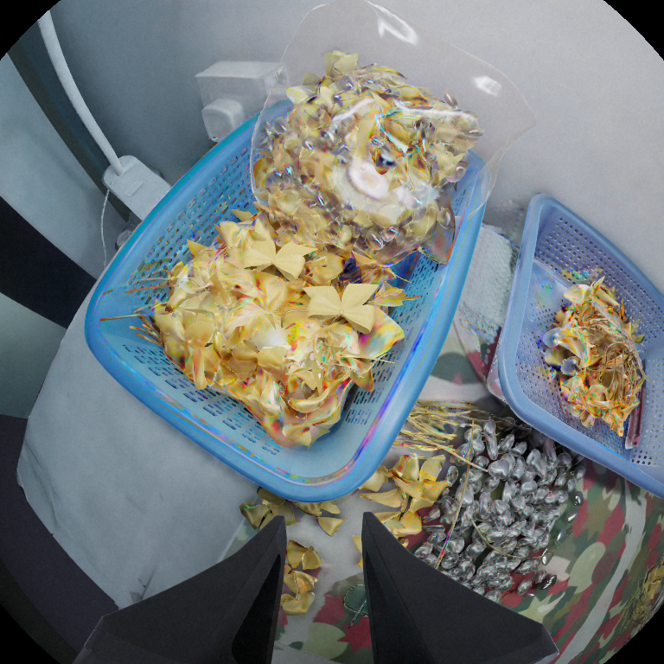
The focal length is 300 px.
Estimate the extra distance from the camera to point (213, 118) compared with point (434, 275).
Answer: Point (213, 118) is 5.3 cm farther back.
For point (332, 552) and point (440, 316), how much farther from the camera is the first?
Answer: 2.4 cm behind.
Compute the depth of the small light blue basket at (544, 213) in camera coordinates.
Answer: 20.1 cm.
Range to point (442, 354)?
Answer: Looks like 21.3 cm.
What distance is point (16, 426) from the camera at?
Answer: I'd estimate 82.7 cm.
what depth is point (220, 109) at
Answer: 20.9 cm.
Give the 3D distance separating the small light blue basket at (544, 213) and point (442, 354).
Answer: Best guess: 16.2 cm.
